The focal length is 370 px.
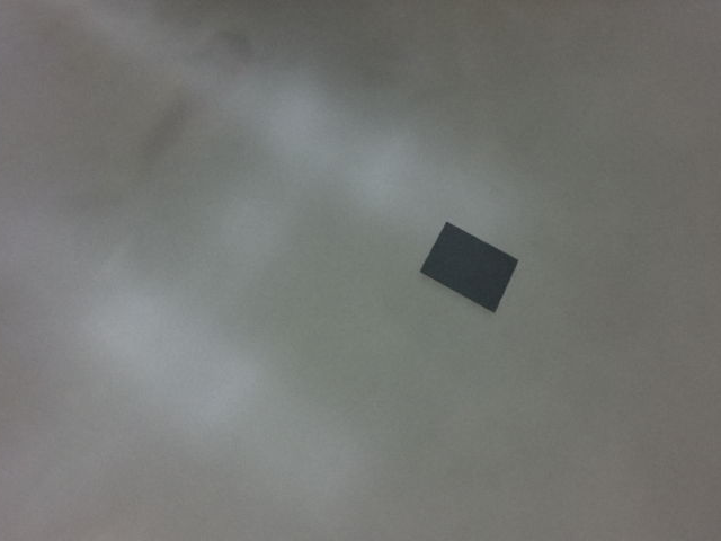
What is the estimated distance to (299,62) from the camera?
0.09 meters

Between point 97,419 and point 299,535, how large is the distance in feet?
0.14

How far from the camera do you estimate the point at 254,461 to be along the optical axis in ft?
0.21

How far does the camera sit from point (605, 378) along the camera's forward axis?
0.07 metres

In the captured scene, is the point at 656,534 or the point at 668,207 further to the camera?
the point at 668,207

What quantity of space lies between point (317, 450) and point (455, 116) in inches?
3.15

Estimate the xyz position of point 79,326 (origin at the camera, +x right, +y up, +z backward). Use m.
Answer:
(-0.054, -0.011, -0.068)

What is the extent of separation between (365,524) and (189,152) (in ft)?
0.27

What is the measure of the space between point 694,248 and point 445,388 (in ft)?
0.22

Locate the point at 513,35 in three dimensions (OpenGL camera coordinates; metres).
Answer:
(0.040, 0.062, -0.099)

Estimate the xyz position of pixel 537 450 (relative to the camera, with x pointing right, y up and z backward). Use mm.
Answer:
(33, -33, -70)

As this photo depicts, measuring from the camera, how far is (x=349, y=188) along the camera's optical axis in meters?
0.08

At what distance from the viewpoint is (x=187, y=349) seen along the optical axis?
0.07 m

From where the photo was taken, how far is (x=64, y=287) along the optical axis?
2.76 inches

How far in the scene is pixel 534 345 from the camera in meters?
0.08

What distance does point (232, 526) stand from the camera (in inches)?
2.42

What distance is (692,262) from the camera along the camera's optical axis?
8.4cm

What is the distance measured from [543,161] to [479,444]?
0.07 m

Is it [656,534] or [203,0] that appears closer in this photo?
[656,534]
